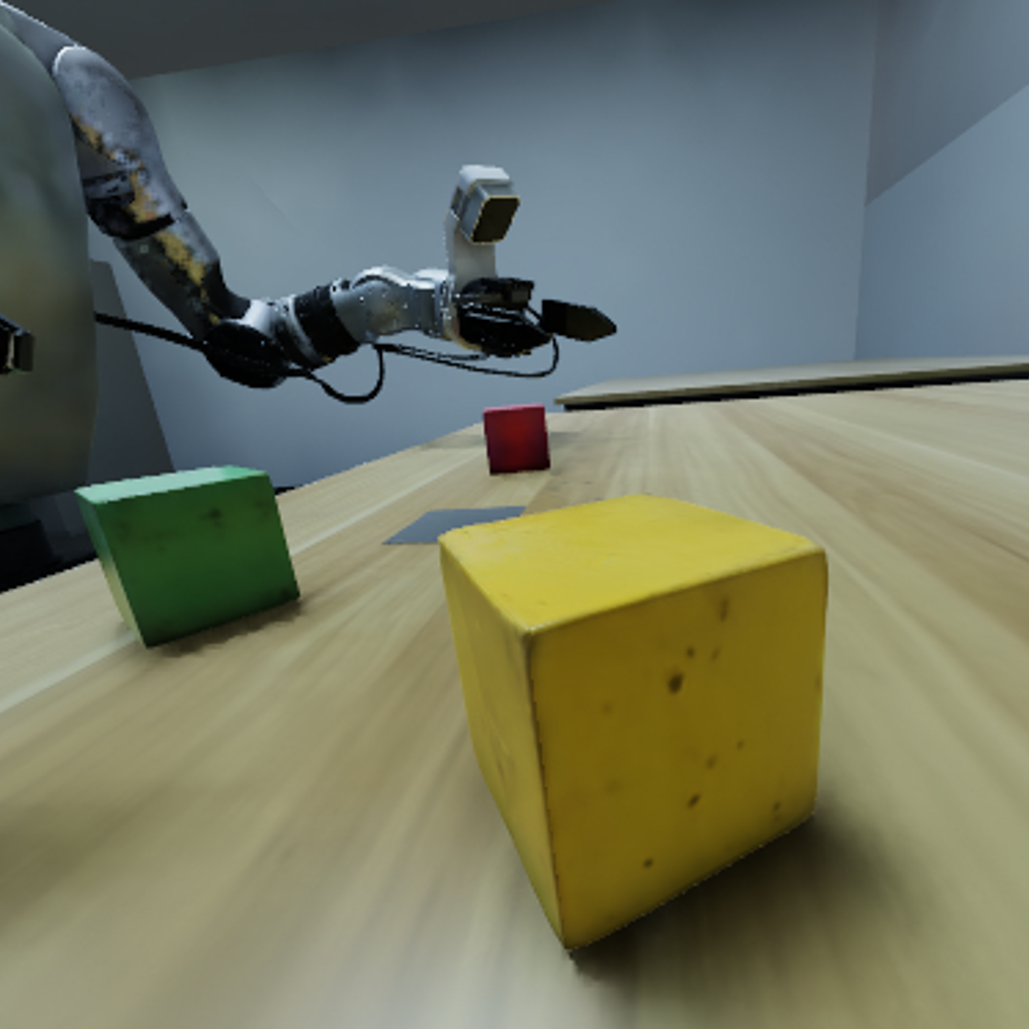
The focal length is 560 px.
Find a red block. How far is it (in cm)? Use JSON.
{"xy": [521, 449], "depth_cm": 35.0}
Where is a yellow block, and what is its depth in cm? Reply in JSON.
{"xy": [595, 686], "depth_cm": 5.3}
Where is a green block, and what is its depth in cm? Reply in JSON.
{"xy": [215, 554], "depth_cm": 15.2}
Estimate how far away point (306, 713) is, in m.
0.11
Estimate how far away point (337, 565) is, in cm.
20.1
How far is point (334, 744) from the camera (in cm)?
10.0
